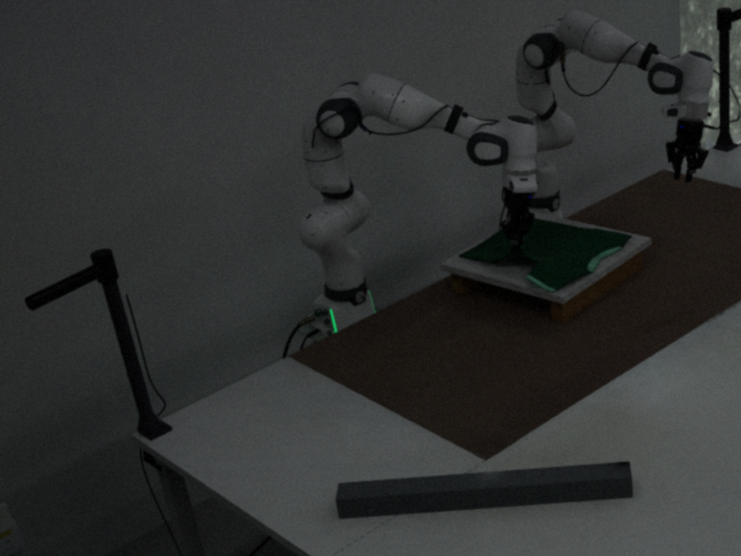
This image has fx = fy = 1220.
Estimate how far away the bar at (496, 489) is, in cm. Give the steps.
Physical size ≈ 61.9 cm
Endpoints: (336, 501), (632, 479)
Size in pixels = √((632 - 336)² + (501 - 479)²) = 297 px
Distance = focal length · physical size / size in pixels = 1220 · 61.9 / 297 = 254.3 cm
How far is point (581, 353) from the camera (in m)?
3.080
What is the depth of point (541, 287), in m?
3.206
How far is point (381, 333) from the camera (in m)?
3.282
